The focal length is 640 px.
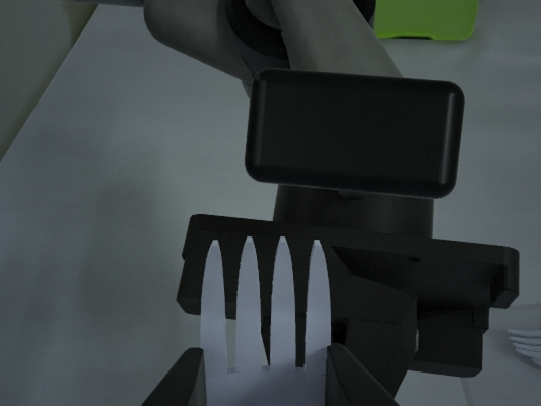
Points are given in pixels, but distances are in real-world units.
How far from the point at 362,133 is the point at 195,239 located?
0.087 meters

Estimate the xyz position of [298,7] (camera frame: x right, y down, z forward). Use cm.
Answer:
(1.0, -6.8, 22.2)

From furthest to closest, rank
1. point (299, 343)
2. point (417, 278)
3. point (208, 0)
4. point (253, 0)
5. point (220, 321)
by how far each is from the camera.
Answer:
point (208, 0) → point (253, 0) → point (417, 278) → point (299, 343) → point (220, 321)

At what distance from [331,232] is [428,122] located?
3.05 inches

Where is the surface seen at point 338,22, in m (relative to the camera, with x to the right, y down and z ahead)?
(0.023, -0.062, 0.218)

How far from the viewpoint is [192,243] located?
0.194 metres

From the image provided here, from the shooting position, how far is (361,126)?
0.397ft

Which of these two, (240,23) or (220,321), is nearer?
(220,321)

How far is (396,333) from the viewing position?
17.6 cm

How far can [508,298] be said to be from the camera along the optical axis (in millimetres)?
187

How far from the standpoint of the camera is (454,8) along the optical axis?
2.545ft

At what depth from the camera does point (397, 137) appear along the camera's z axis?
12.0 centimetres

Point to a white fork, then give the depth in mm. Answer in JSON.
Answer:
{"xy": [228, 391], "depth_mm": 116}

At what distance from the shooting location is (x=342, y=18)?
0.718 ft

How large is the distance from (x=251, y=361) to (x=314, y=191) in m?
0.099

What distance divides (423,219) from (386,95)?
0.096 m

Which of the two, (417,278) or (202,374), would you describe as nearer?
(202,374)

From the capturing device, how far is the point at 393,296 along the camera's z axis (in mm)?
182
